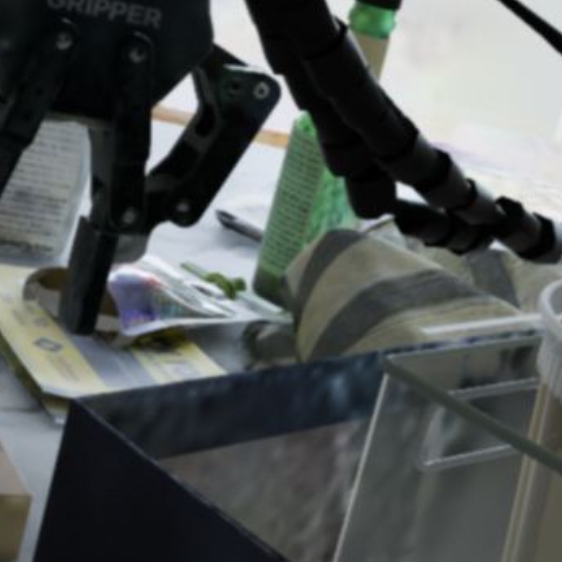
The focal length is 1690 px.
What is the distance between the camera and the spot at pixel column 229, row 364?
The distance between the lens and the spot at pixel column 229, row 364 is 792 mm.
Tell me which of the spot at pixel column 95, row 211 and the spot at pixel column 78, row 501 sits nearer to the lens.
Between the spot at pixel column 95, row 211 and the spot at pixel column 78, row 501, the one more in the foreground is the spot at pixel column 78, row 501.
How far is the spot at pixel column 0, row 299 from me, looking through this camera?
Along the camera's viewing axis, the spot at pixel column 0, row 299 is 774 mm out.
